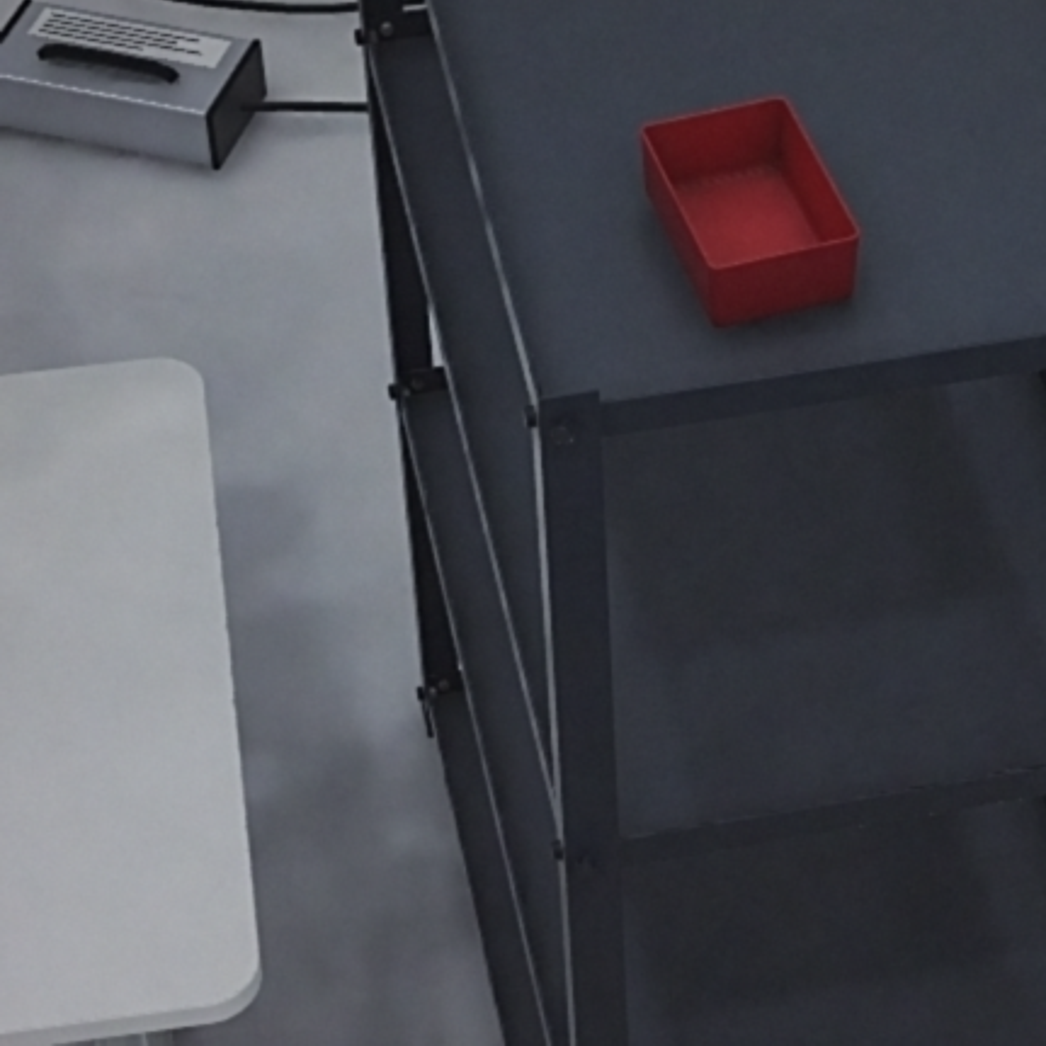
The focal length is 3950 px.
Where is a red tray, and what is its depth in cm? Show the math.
Pixel: (785, 251)
Endpoints: (674, 247), (827, 171)
Apparent span = √((827 - 674)² + (247 - 171)²) = 171 px
Actual span ≈ 9.2 cm
Distance = focal length · actual span / apparent span = 3950 · 9.2 / 171 = 212.5 cm
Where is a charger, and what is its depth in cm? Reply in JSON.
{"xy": [42, 71], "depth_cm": 386.3}
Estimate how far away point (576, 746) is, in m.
2.199
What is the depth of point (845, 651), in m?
2.405
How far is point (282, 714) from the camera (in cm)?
333.4
